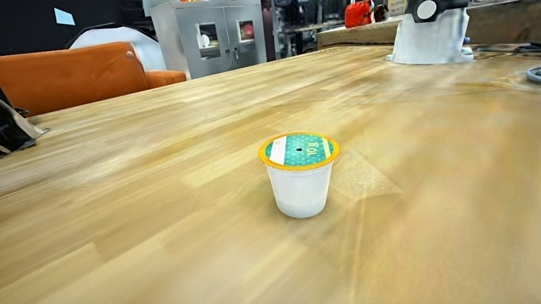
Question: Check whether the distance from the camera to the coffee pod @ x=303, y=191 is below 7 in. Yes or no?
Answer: Yes

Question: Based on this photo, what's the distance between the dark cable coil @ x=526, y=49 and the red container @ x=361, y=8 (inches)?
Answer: 24.3 in

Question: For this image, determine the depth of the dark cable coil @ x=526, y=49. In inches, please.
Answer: 20.4 in

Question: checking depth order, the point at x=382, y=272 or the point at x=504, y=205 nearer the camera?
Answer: The point at x=382, y=272

